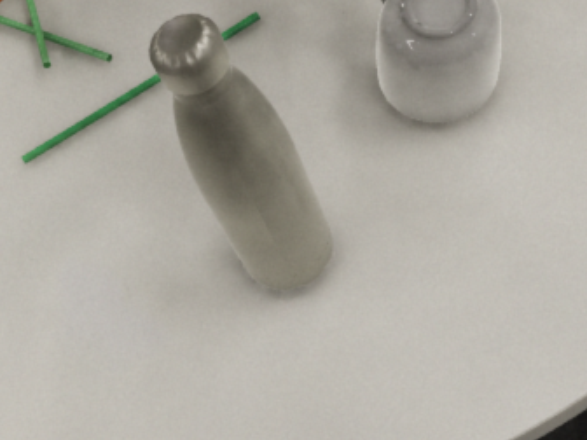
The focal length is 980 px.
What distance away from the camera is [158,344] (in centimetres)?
73.7

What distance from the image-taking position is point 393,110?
0.80 m

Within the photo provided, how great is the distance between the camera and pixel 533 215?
720 millimetres

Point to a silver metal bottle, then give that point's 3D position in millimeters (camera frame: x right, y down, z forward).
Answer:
(287, 240), at (-5, 14, 670)

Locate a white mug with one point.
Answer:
(423,32)

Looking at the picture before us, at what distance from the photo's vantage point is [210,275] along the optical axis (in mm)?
759

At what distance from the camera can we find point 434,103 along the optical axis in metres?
0.75

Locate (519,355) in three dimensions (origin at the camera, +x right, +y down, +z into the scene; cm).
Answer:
(14.7, 8.9, 66.9)

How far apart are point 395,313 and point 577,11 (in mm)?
291

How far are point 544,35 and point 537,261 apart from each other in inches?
7.90

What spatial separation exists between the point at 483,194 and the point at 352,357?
0.511 ft

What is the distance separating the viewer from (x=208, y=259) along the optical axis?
2.516ft

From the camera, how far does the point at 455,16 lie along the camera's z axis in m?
0.70

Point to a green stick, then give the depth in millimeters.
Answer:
[67, 133], 866 millimeters

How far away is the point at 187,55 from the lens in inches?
21.04

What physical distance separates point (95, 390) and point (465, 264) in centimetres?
28.8

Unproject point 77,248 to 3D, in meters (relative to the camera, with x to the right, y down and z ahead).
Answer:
(-0.180, 0.024, 0.804)
